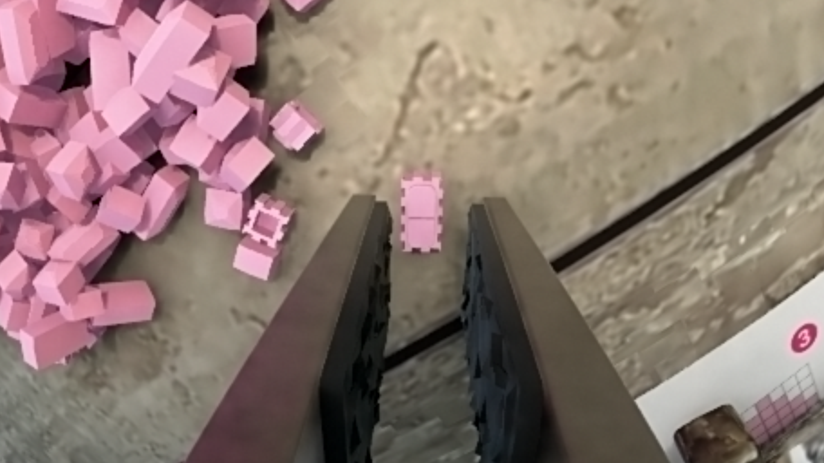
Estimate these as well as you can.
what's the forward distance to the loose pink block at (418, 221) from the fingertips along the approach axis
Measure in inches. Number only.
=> 0.5
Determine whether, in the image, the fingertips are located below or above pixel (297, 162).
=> below
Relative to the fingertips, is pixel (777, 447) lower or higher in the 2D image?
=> lower
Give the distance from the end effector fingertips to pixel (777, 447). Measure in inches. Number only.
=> 4.7
